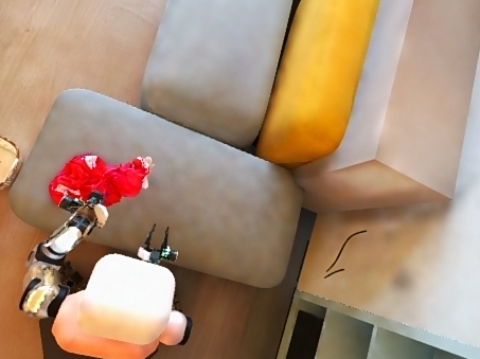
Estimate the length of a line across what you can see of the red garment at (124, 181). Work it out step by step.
Real size ≈ 10.9 cm
Edges: (118, 166), (130, 196)
Apparent size = √((130 - 118)² + (196 - 166)²) = 32 px
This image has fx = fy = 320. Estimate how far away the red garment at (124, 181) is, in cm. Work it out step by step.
Depth = focal length · real size / apparent size = 320 · 10.9 / 32 = 109.0 cm
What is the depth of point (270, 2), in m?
1.642
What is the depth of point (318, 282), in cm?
172.3
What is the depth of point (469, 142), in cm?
121.2
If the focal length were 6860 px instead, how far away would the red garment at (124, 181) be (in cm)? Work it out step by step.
Depth = focal length · real size / apparent size = 6860 · 10.9 / 32 = 2336.7 cm
